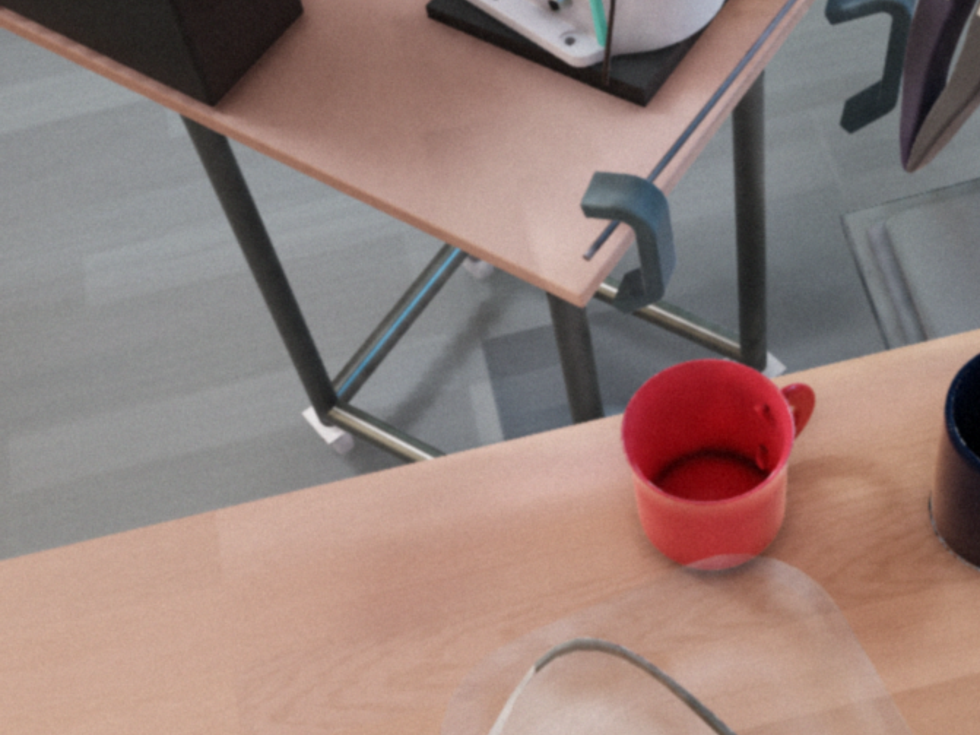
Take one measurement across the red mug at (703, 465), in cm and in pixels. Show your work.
True size ≈ 11.0 cm
Edge pixels: (676, 562), (733, 361)
Apparent size = √((733 − 676)² + (562 − 361)²) = 209 px
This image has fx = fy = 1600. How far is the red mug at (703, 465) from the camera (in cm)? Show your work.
Distance from the camera = focal length × true size ÷ apparent size = 1600 × 11.0 ÷ 209 = 84.2 cm
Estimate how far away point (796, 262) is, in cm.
209.1
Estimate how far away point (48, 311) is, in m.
2.186
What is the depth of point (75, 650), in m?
0.871
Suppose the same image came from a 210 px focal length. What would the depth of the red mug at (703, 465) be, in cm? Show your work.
Distance from the camera = focal length × true size ÷ apparent size = 210 × 11.0 ÷ 209 = 11.1 cm
